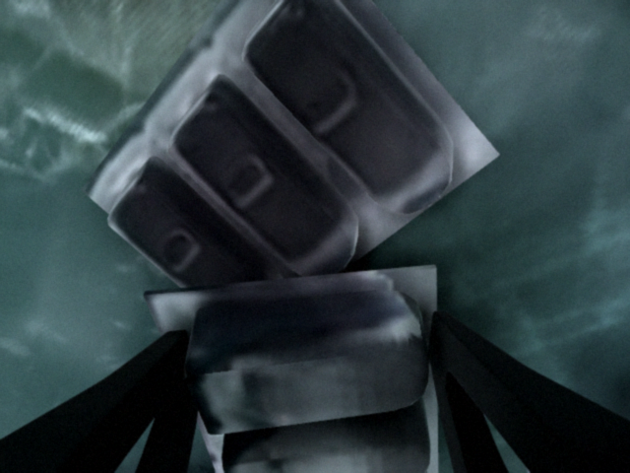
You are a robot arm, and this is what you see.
Query: Okay, the point at (x=571, y=413) versus the point at (x=212, y=177): which one's closer to the camera?
Result: The point at (x=571, y=413)
Query: Looking at this photo, what's the depth of the point at (x=320, y=12)?
Result: 0.086 meters
Query: From the camera, how far is the point at (x=220, y=374)?
Result: 0.088 meters
